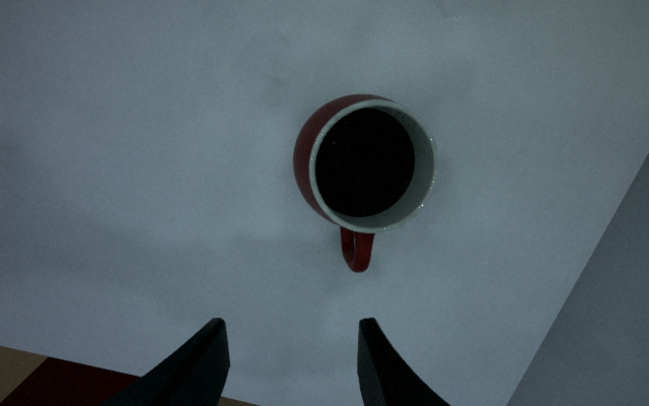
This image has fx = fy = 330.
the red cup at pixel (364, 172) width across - 9cm
